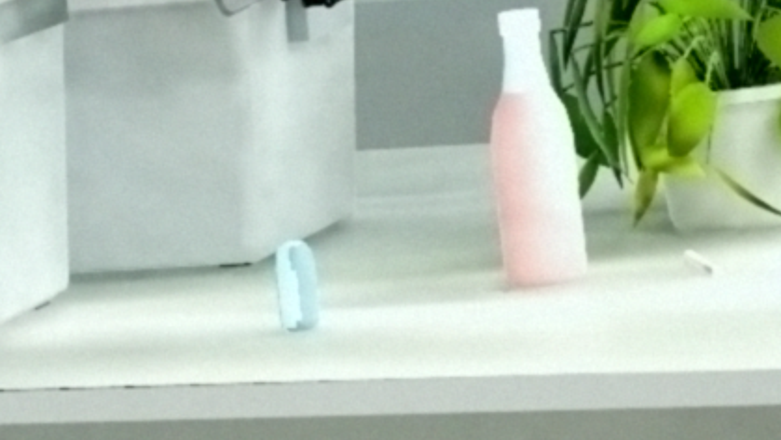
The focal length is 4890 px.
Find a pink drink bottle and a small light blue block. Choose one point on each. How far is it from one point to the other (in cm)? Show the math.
Pink drink bottle: pixel (535, 114), depth ≈ 361.8 cm
Small light blue block: pixel (291, 276), depth ≈ 356.4 cm
Difference in the image plane ≈ 21.8 cm
Depth difference = 361.8 − 356.4 = 5.4 cm
Total distance = √(difference in the image plane² + depth difference²) = √(21.8² + 5.4²) = 22.5 cm
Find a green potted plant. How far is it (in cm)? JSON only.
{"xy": [748, 123], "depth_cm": 377.1}
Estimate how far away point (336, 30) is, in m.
4.021
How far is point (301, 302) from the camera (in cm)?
356.7
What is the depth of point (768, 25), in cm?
378.0
